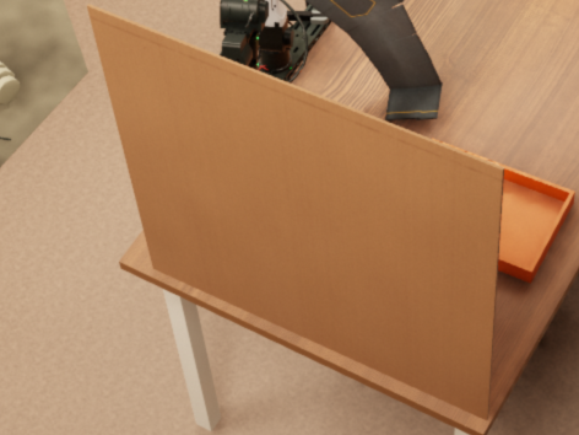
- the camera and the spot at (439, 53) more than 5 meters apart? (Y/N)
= N
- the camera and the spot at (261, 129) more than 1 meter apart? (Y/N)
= Y
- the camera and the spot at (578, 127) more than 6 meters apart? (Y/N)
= N
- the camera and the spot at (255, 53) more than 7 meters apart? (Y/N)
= N
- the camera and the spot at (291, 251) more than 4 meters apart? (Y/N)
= N
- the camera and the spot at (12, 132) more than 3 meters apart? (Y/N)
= Y
